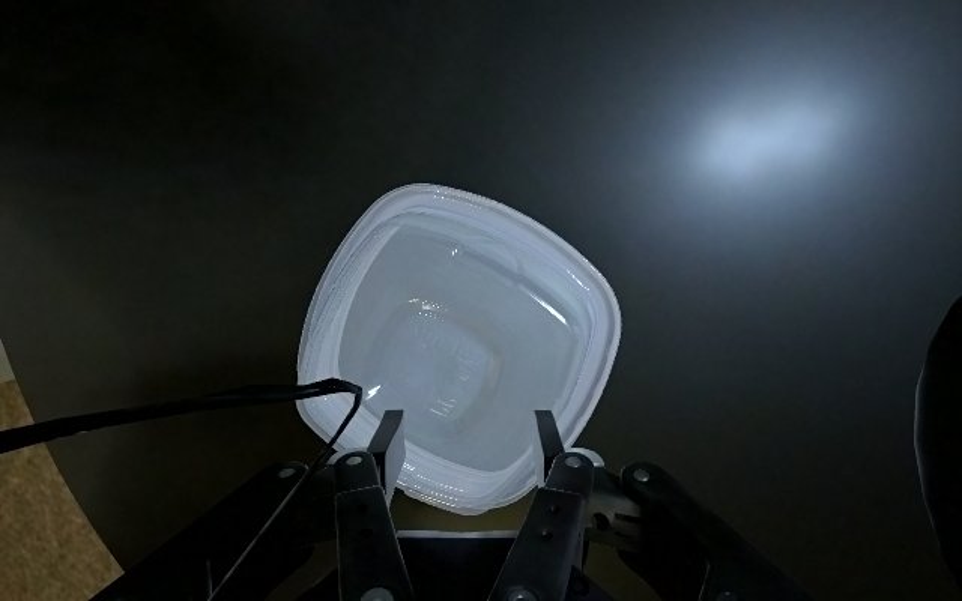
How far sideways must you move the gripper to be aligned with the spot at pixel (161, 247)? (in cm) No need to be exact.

left 23 cm

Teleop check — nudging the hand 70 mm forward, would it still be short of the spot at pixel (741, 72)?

yes

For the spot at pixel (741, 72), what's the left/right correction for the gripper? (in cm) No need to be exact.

right 15 cm

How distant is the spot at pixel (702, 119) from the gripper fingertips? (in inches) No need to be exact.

roughly 8 in

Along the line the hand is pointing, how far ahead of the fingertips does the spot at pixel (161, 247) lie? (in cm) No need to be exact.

roughly 15 cm

